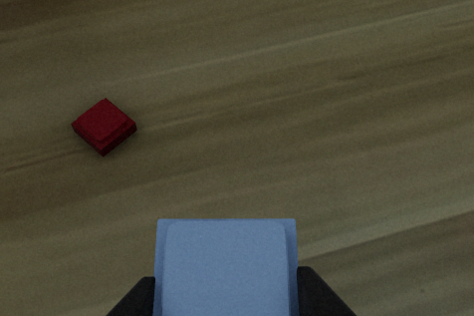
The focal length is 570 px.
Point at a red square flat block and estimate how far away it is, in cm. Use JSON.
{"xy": [99, 129], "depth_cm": 38.5}
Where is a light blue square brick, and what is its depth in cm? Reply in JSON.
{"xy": [241, 285], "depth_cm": 11.8}
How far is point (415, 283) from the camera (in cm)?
35.0
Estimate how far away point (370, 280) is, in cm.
35.0
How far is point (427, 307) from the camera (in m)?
0.34
